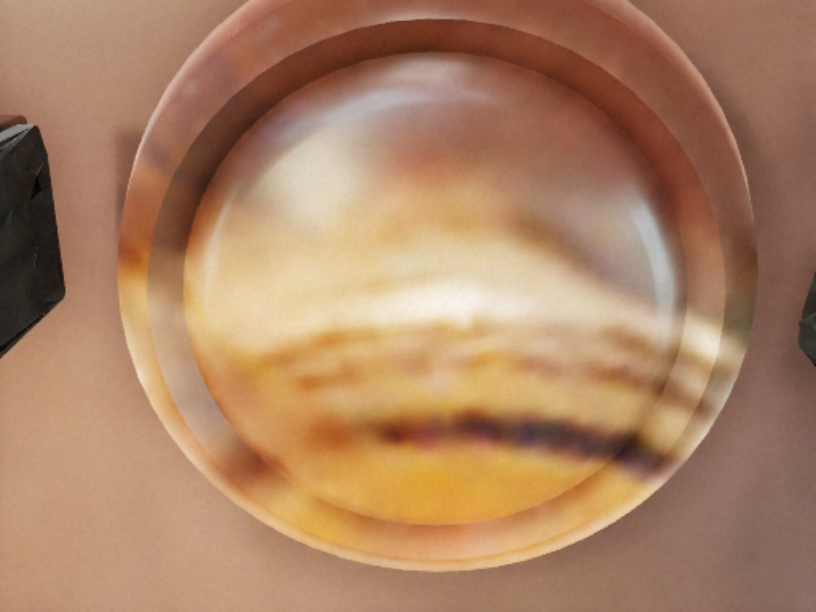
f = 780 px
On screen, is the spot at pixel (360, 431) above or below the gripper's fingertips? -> Below.
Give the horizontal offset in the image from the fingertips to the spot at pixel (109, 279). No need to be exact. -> Left 5 cm.
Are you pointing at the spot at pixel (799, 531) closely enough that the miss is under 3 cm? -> No.
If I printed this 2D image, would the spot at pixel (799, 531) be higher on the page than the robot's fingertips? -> No.
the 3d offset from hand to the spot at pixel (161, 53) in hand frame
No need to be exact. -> Left 4 cm, up 2 cm, forward 2 cm.
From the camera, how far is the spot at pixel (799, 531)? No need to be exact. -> 13 cm.
